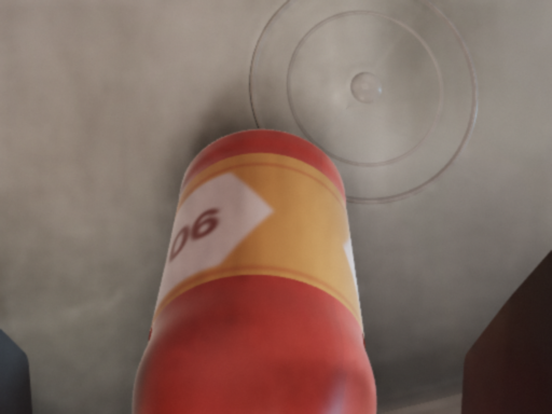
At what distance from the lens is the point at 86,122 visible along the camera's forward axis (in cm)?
14.1

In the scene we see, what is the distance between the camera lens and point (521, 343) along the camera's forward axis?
0.210 ft

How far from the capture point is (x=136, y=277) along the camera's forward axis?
138 millimetres

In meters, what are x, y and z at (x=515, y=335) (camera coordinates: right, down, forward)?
(0.025, 0.013, 0.065)

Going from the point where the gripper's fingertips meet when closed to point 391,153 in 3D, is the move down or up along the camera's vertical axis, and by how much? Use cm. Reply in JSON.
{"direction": "up", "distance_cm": 3.7}

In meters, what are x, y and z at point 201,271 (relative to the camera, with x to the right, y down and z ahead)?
(-0.011, 0.009, 0.091)

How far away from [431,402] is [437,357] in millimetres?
10

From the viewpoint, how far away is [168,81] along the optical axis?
144 millimetres

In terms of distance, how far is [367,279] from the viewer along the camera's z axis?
0.145 metres

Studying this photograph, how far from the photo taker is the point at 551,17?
0.158m

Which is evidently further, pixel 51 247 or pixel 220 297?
pixel 51 247

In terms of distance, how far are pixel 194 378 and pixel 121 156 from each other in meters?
0.076

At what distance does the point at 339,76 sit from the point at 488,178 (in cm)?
4.4

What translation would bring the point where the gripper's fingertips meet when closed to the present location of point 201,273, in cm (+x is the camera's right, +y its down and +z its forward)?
(-0.7, -1.5, 0.7)

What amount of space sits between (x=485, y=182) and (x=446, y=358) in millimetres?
43

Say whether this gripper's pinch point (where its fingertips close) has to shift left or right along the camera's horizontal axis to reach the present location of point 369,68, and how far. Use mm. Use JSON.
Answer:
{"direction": "right", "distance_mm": 26}

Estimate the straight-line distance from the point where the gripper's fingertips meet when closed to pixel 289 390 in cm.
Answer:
1.1

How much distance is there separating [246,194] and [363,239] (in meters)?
0.050

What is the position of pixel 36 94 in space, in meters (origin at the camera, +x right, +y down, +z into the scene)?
(-0.054, -0.025, 0.140)

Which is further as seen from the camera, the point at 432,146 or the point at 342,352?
the point at 432,146

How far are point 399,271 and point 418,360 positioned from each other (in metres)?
0.021

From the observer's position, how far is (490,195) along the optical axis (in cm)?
15.1

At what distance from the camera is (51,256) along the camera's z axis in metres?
0.136

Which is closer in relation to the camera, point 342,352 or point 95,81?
point 342,352

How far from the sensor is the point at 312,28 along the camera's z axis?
15.0 centimetres
